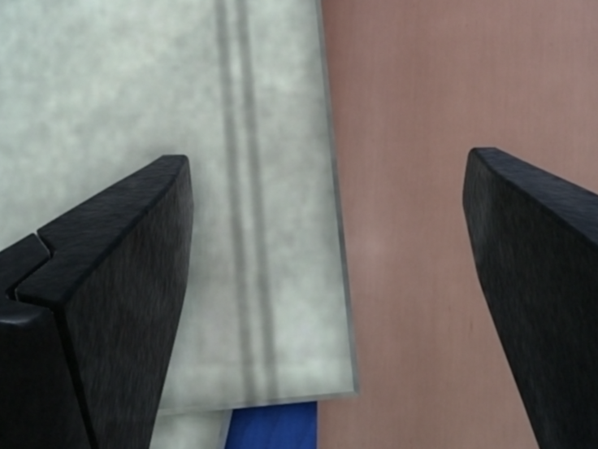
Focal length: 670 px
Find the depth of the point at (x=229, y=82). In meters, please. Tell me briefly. The point at (x=229, y=82) sits 0.12 m from the camera.
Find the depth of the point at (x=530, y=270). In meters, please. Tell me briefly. The point at (x=530, y=270) sits 0.08 m from the camera.
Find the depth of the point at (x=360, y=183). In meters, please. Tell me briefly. The point at (x=360, y=183) sits 0.21 m from the camera.
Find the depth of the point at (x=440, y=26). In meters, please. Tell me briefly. The point at (x=440, y=26) sits 0.22 m from the camera.
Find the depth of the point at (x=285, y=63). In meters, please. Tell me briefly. The point at (x=285, y=63) sits 0.12 m from the camera.
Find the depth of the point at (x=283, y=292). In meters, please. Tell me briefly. The point at (x=283, y=292) sits 0.12 m from the camera.
